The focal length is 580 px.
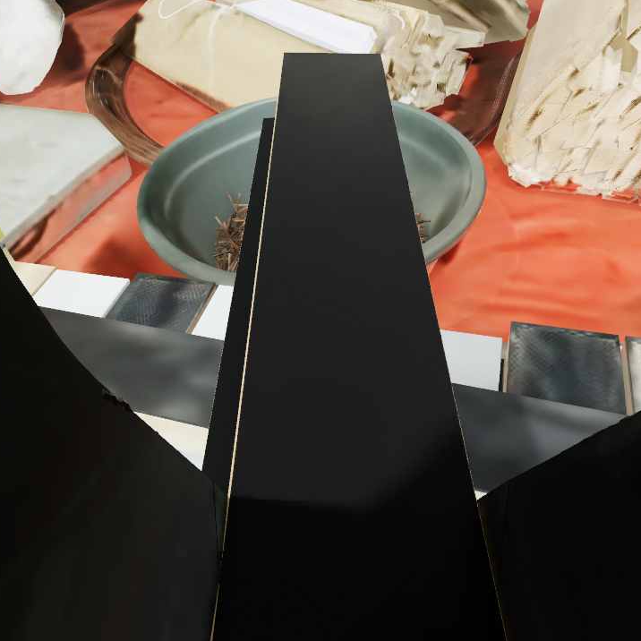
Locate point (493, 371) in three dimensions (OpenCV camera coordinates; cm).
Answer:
(7.1, 2.1, 24.0)

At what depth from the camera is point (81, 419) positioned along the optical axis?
1.57 inches

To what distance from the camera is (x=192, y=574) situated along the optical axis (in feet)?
0.226

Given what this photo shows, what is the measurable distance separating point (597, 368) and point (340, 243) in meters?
0.149

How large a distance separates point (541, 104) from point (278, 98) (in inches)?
20.19

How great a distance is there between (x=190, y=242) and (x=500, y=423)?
0.425 m

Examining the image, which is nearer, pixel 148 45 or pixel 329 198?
pixel 329 198

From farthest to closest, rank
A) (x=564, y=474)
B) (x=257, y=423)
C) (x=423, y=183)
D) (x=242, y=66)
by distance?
(x=242, y=66) > (x=423, y=183) > (x=257, y=423) > (x=564, y=474)

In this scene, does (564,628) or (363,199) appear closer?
(564,628)

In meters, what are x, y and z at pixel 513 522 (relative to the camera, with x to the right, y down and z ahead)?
(0.026, 0.027, 0.079)

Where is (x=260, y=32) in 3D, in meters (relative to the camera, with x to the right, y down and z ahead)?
(-0.076, -0.362, 0.730)

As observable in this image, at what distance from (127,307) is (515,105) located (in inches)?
21.08

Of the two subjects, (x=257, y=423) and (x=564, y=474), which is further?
(x=257, y=423)

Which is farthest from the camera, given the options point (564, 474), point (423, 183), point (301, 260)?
point (423, 183)

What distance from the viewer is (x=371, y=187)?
15.9 centimetres

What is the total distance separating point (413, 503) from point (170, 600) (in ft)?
0.142

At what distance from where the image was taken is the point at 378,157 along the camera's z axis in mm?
171

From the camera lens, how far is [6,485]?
31 millimetres

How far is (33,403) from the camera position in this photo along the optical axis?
0.034 m

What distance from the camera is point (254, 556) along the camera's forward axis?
0.279 ft

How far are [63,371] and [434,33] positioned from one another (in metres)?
0.784

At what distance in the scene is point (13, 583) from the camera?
0.032 m

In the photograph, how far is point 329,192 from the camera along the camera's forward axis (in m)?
0.157
